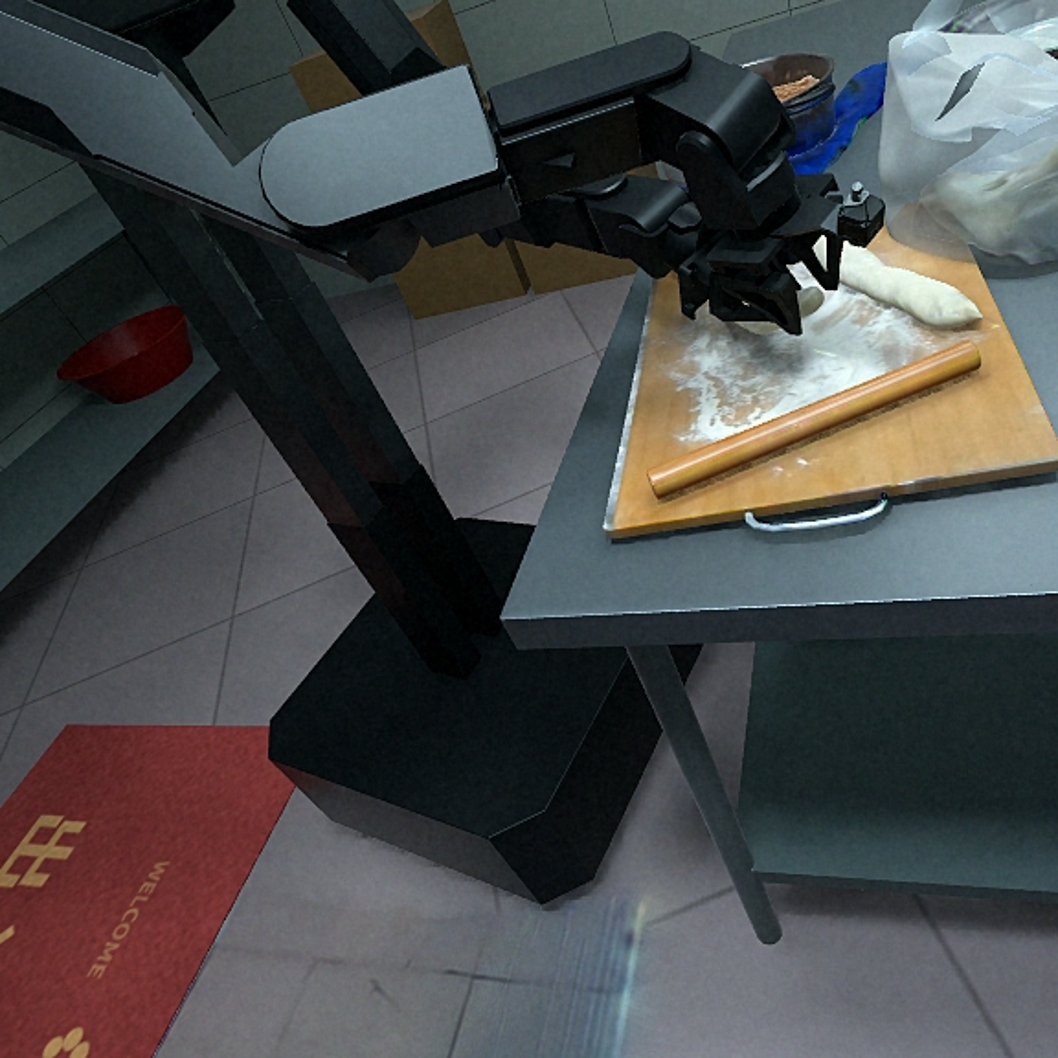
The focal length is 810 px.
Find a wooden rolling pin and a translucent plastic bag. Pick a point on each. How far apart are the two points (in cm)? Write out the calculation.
Wooden rolling pin: pixel (676, 474), depth ≈ 65.6 cm
Translucent plastic bag: pixel (985, 160), depth ≈ 70.9 cm
Offset in the image plane ≈ 38.9 cm
Depth offset = 70.9 - 65.6 = 5.3 cm
Straight-line distance = sqrt(offset in the image plane^2 + depth offset^2) = sqrt(38.9^2 + 5.3^2) = 39.3 cm
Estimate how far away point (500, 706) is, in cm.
130.0
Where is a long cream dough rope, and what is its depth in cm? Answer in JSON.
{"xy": [873, 276], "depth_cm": 78.8}
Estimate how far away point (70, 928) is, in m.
1.546
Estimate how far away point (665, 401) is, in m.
0.785
